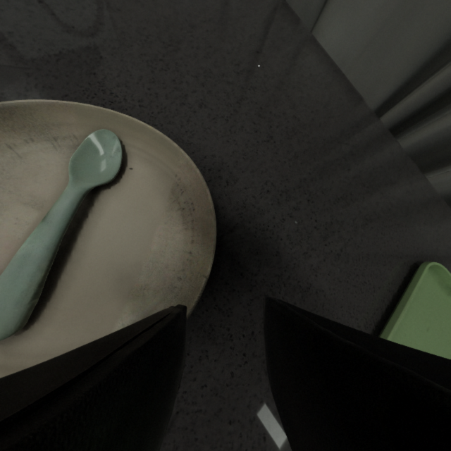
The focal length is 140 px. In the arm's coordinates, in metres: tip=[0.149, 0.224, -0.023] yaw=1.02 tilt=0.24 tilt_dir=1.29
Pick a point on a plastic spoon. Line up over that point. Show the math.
Plastic spoon: pixel (15, 310)
Where the gripper would land: (207, 291)
Offset right in the picture ≈ -0.119 m
Offset up in the picture ≈ 0.000 m
Picture right, in the arm's axes = (cos(yaw), sin(yaw)) = (cos(1.02), sin(1.02)) = (0.523, 0.852)
Picture up, in the arm's axes = (-sin(yaw), cos(yaw)) = (-0.852, 0.523)
Move = offset right × picture right + offset up × picture up = -0.119 × (0.523, 0.852) + 0.000 × (-0.852, 0.523) = (-0.062, -0.101) m
New position = tip + move = (0.149, 0.224) + (-0.062, -0.101) = (0.087, 0.123) m
Length of the move = √((-0.062)² + (-0.101)²) = 0.119 m
Lined up before moving (within 0.02 m)? 0.119 ≥ 0.02, so no
